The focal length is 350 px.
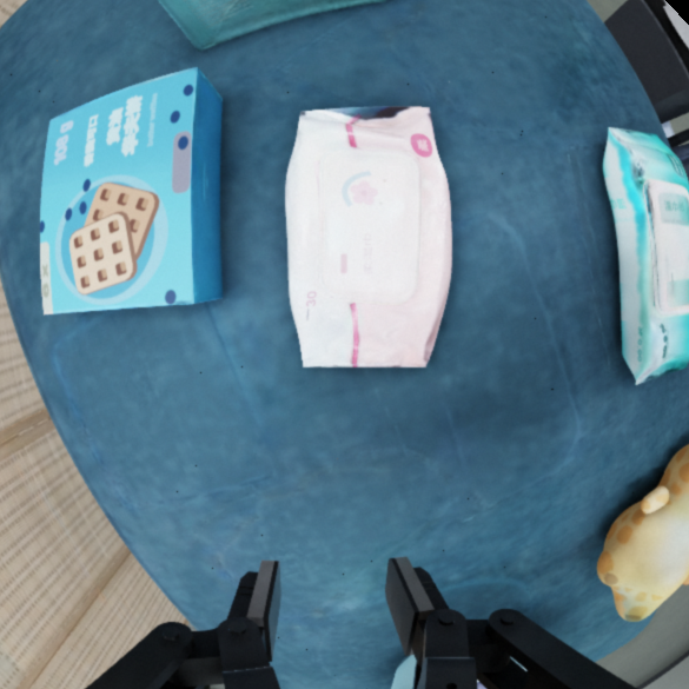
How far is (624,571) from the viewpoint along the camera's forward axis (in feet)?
0.667

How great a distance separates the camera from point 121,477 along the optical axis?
10.72 inches

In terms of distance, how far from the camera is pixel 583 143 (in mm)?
210

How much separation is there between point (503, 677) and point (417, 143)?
0.850 feet

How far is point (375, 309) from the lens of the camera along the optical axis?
8.38 inches

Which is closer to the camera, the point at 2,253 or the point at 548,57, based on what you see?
the point at 548,57

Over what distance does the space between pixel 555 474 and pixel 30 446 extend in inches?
38.80

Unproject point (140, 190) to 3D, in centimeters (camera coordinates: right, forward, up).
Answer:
(-12.3, 17.5, 9.8)

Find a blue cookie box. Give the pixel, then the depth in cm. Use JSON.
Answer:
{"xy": [116, 160], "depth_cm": 17.1}

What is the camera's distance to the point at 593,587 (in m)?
0.292

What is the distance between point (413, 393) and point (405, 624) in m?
0.173

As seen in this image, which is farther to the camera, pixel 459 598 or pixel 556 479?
pixel 459 598

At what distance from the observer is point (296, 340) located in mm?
244

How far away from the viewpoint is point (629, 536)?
22.0cm

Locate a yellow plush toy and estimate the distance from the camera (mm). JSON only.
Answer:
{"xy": [642, 554], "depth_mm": 198}

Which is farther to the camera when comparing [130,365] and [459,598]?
[459,598]

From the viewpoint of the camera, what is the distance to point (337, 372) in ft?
0.814

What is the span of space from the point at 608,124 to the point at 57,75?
536mm

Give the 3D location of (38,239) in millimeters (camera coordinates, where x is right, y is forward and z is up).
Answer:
(-288, 231, 106)

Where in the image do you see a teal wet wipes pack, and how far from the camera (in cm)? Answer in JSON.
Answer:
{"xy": [653, 338], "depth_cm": 19.3}
